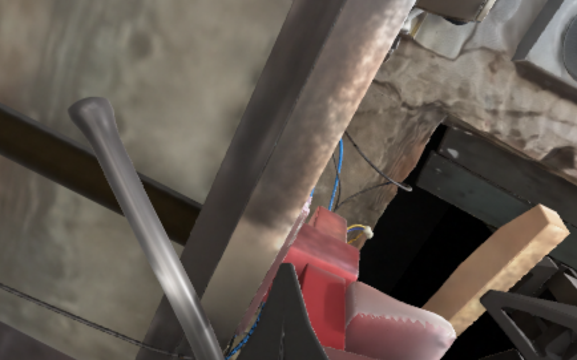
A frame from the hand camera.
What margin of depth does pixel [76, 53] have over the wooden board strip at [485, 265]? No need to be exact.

27 cm

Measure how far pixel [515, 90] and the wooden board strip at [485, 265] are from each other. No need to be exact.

32 cm

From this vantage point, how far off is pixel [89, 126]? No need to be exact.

9 cm

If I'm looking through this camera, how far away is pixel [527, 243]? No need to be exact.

25 cm

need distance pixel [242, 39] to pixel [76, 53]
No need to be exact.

29 cm

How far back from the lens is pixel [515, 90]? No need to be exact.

47 cm

